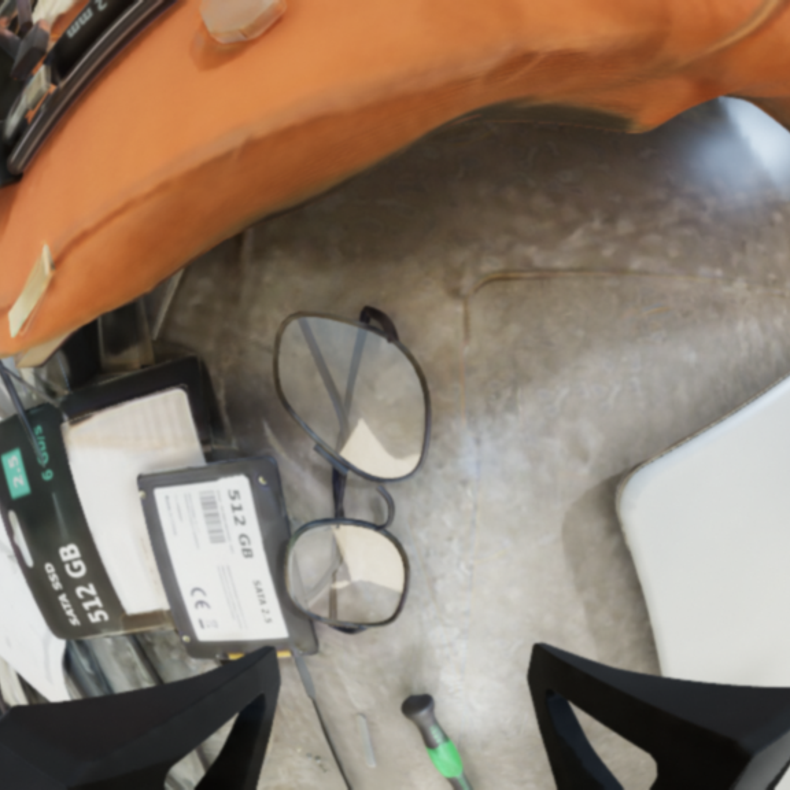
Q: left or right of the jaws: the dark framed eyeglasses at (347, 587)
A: From what I can see, left.
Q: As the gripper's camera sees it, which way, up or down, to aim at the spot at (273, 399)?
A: It's up.
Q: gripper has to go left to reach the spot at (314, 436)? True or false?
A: True.
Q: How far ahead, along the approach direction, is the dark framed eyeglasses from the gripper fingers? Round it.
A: Approximately 0.05 meters.
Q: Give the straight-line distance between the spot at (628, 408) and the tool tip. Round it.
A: Around 0.11 meters to the spot at (628, 408).
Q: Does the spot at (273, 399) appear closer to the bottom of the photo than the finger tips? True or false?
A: False.
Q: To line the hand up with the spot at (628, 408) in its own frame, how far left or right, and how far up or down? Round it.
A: It's 0.08 meters right and 0.07 meters up in the gripper's frame.
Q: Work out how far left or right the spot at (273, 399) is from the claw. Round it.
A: That's 0.05 meters left.
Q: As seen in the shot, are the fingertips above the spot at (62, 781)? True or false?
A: True.
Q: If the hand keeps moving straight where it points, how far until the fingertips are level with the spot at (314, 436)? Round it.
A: Close to 0.05 meters.
